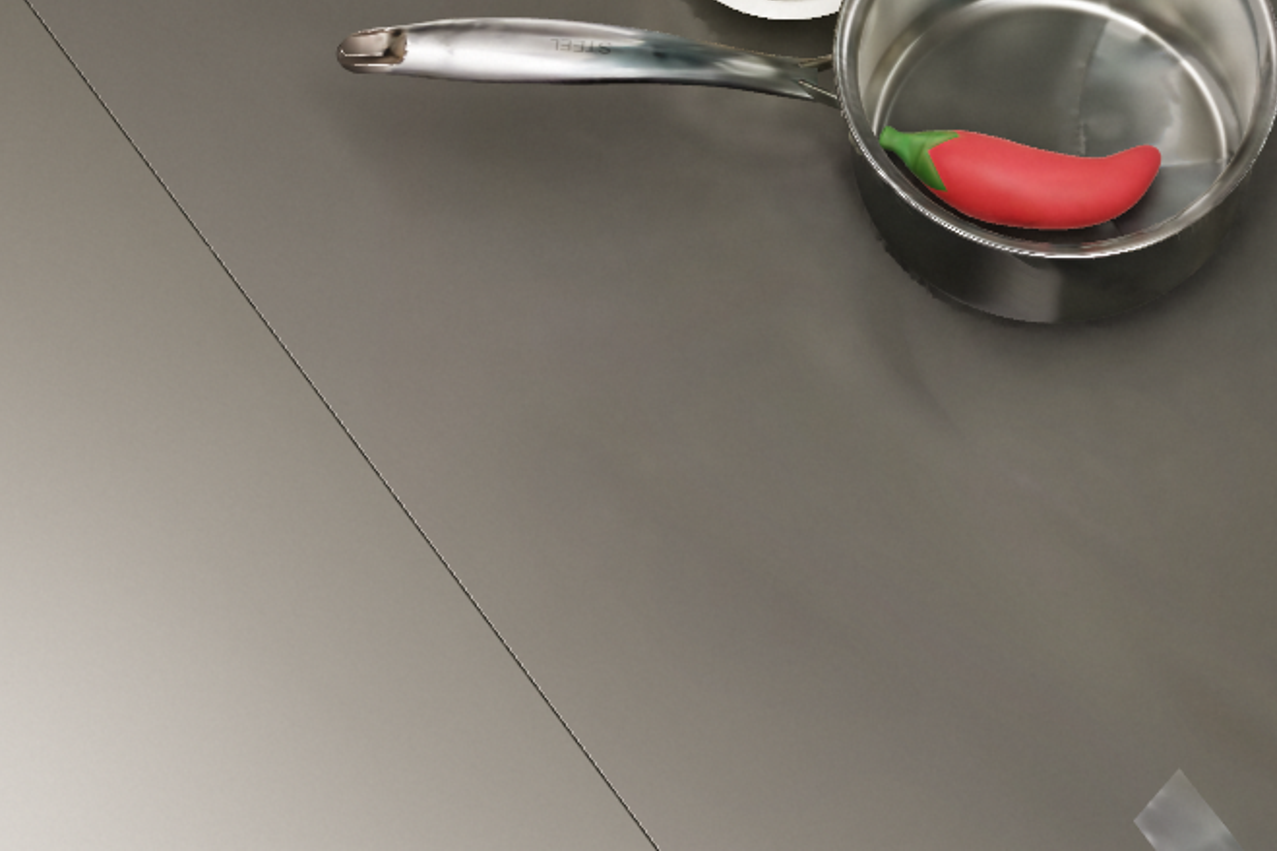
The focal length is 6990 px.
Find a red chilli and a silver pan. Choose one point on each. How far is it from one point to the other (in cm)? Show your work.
Red chilli: pixel (1084, 189), depth ≈ 285.6 cm
Silver pan: pixel (1179, 37), depth ≈ 292.2 cm
Difference in the image plane ≈ 7.3 cm
Depth difference = 292.2 − 285.6 = 6.6 cm
Total distance = √(difference in the image plane² + depth difference²) = √(7.3² + 6.6²) = 9.8 cm
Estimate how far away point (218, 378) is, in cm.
283.0
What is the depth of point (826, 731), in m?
2.759
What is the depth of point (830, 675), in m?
2.771
